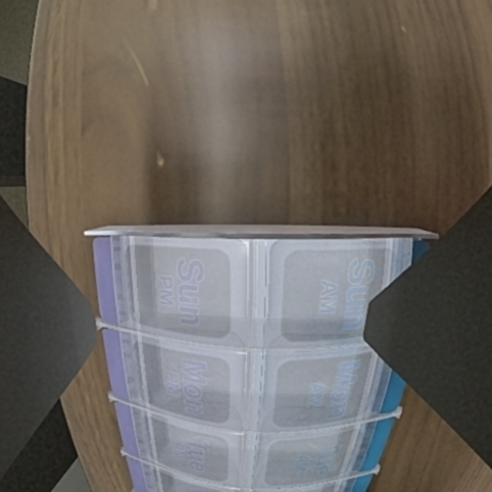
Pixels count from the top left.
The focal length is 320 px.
Prompt: Follow the gripper's pointing line: does it get within 2 cm of the point at x=195, y=169? Format: JSON
Response: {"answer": false}

Prompt: How far does the TCP still need to travel forward to reach the level of the point at x=215, y=72? Use centimeters. Format: JSON
Response: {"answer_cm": 3.5}

Prompt: Camera view: the point at x=398, y=52 left or right of the gripper? Format: JSON
Response: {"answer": "right"}

